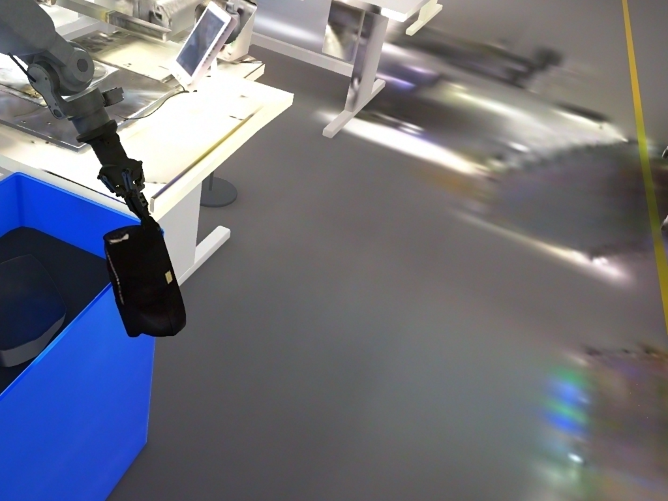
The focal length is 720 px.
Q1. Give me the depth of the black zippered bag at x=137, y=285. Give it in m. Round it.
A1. ~1.4 m

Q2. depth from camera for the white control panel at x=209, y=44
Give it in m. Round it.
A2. ~1.9 m

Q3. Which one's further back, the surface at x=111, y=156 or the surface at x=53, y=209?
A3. the surface at x=53, y=209

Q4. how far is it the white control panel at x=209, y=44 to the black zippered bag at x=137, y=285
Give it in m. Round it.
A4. ~0.8 m

